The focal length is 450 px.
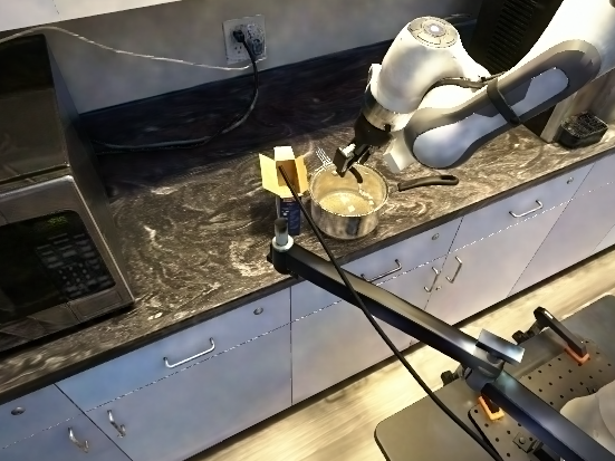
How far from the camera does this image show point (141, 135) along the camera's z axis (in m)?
1.222

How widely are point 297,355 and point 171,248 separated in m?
0.498

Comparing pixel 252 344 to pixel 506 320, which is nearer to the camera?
pixel 252 344

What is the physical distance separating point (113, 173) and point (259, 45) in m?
0.502

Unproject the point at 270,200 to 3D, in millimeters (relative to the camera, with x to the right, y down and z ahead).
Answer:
(-88, -72, 1082)

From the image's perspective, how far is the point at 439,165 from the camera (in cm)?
64.1

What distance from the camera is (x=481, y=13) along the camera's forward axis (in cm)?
130.0

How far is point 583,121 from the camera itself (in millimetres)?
1239

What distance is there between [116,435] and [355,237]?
0.753 meters

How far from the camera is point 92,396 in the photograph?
0.927m

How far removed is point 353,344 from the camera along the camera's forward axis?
140.2 centimetres

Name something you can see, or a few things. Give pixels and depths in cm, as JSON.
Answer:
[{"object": "cupboard door", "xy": [589, 218], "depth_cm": 162.1}]

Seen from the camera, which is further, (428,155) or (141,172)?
(141,172)

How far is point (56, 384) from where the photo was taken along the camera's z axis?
84.2 centimetres

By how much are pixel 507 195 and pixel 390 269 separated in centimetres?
35.4

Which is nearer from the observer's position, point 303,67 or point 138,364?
point 138,364

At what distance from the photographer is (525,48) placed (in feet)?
3.964

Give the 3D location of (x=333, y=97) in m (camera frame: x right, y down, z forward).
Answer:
(0.079, -0.406, 1.374)
